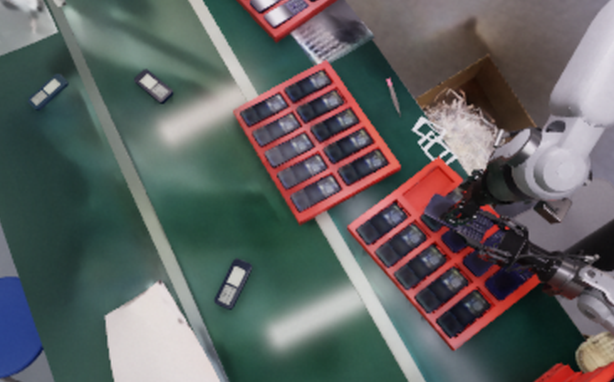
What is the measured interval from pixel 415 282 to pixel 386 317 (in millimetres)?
107

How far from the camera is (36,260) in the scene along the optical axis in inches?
50.32

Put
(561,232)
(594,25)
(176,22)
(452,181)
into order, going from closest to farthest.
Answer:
(594,25)
(452,181)
(176,22)
(561,232)

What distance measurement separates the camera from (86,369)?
115.8 cm

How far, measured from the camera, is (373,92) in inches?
55.37

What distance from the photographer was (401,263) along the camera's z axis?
3.897 feet

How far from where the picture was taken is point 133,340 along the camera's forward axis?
3.850 ft

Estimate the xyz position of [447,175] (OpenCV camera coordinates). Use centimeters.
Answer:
(34.6, -3.5, 127.0)

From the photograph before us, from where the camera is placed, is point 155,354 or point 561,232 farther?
point 561,232

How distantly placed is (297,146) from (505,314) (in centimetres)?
65.3

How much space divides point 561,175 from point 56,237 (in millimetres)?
1196

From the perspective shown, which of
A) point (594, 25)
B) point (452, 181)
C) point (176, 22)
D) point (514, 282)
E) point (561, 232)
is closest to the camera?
point (594, 25)

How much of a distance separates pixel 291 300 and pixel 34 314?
66.8cm

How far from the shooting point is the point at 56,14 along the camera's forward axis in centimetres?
159.0

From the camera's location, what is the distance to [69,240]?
129.5 centimetres

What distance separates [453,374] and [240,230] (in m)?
0.618

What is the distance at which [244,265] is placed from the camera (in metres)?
1.227

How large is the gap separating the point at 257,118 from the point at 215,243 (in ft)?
1.173

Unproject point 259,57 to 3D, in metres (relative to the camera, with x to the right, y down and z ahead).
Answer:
(-0.141, -0.379, 1.478)

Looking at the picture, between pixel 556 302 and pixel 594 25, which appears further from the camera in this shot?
pixel 556 302

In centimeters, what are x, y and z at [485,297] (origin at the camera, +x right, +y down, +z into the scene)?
(41.2, 24.9, 115.6)

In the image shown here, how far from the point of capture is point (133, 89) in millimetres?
1470

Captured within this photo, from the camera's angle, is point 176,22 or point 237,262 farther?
point 176,22
